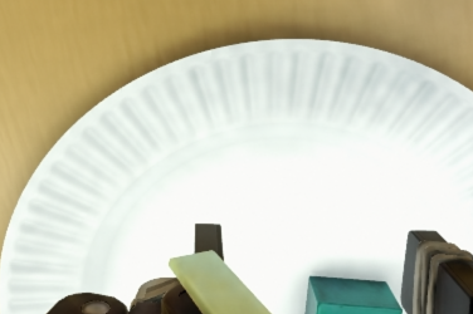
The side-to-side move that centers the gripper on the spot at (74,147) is 2.9 inches to the left.
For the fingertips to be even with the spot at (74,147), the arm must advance 2.7 inches.
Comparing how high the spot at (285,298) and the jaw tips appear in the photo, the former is lower.
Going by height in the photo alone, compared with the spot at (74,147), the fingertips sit lower.
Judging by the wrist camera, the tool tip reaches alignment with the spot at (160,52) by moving up.
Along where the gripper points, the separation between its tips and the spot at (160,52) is 3.5 inches.
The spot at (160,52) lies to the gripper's left.
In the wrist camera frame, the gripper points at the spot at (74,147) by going up.
